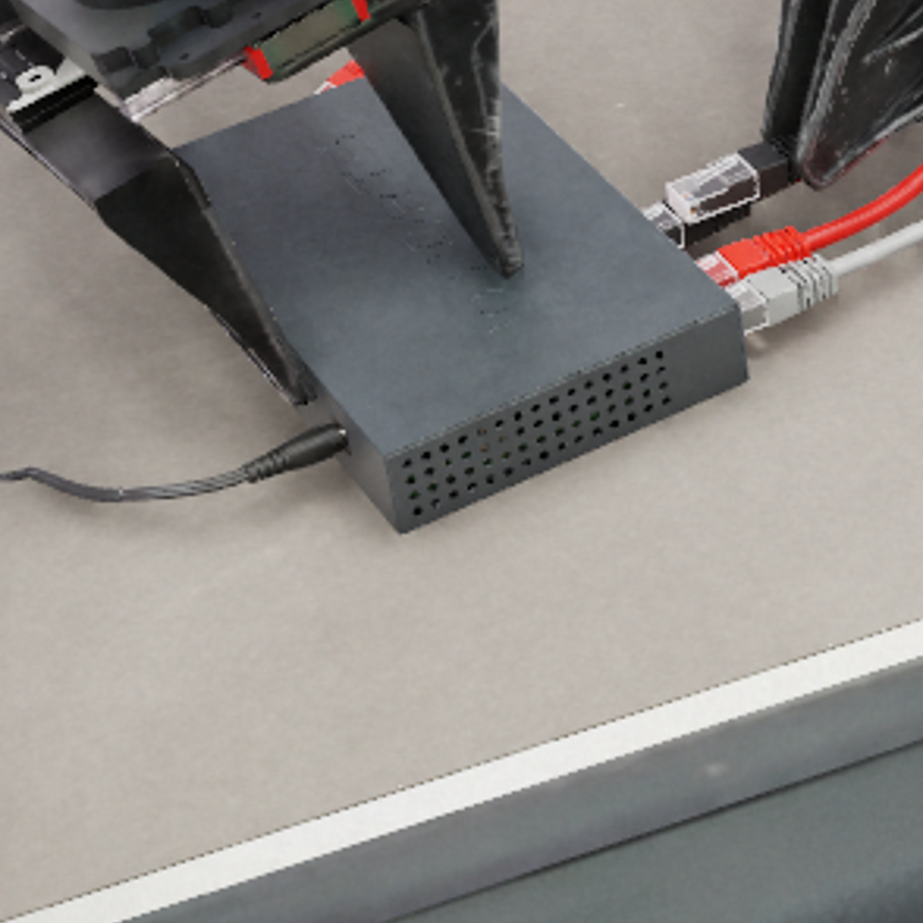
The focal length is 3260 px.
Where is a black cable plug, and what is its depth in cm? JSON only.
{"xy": [755, 180], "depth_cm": 85.7}
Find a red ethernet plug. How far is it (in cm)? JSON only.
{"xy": [780, 252], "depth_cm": 84.8}
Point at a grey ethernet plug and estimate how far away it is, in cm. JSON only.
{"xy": [786, 280], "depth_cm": 83.9}
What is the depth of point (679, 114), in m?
0.940
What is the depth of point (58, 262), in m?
0.904
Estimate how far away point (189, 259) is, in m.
0.781
